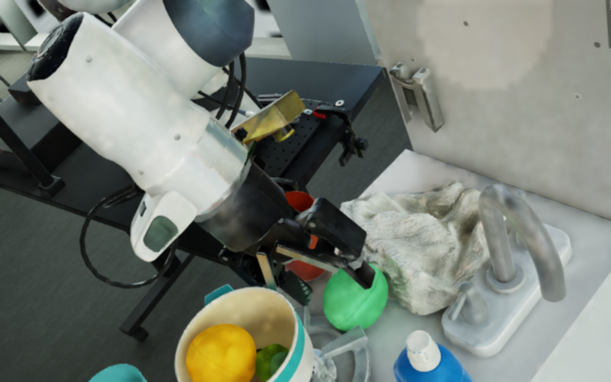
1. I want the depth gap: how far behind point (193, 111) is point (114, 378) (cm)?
The additional distance from the camera to point (114, 378), beyond point (193, 111), is 11.1 cm.
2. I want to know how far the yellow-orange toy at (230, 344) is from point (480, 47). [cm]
Taking depth into account, the yellow-orange toy at (230, 344) and point (480, 47) are 36.3 cm apart.
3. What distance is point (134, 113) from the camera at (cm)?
The depth of point (134, 113) is 49.7 cm.
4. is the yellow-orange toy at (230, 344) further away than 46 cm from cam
Yes.
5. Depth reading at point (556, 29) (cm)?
Relative to the camera, point (556, 29) sits at a depth of 53.6 cm.
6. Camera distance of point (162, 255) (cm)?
The range from the camera to point (162, 255) is 243.2 cm.
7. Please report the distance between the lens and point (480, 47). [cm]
From the viewpoint of this photo, point (480, 47) is 61.3 cm away.
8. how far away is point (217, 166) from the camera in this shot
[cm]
Measured from the camera, point (217, 166) is 53.2 cm away.
